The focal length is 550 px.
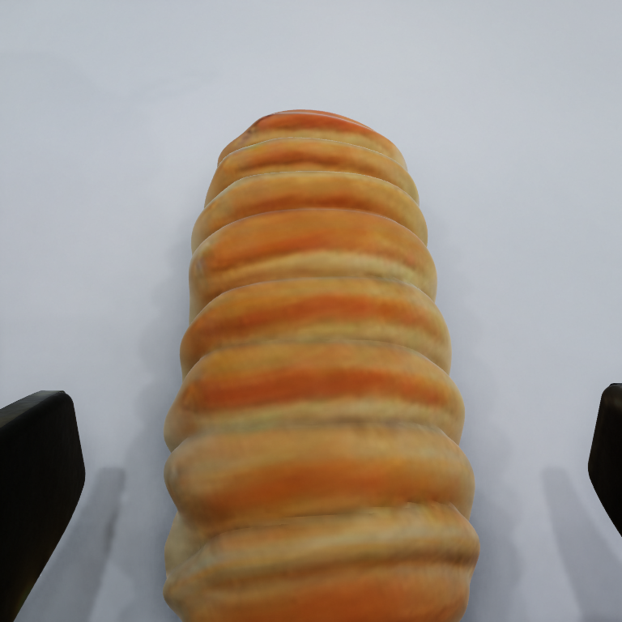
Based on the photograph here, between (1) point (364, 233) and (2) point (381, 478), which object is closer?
(2) point (381, 478)

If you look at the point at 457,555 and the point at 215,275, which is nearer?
the point at 457,555

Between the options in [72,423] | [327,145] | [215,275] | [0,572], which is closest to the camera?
[0,572]

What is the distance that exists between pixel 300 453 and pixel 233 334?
0.103 ft

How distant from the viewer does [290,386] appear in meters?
0.100

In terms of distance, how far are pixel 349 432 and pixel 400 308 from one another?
31 mm

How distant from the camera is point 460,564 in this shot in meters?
0.097

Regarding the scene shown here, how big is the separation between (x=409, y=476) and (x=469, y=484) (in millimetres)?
17

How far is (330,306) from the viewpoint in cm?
11.2

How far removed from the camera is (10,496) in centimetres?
8.3

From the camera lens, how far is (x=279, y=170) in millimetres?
145

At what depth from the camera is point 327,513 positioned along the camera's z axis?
0.092 m

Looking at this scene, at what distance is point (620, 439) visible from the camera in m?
0.098

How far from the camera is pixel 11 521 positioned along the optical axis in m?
0.083

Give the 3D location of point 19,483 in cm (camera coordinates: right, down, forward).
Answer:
(-4.5, 2.7, 8.5)

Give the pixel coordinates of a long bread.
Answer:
(344, 392)

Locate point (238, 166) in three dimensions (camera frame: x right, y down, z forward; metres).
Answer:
(-0.020, -0.039, 0.149)
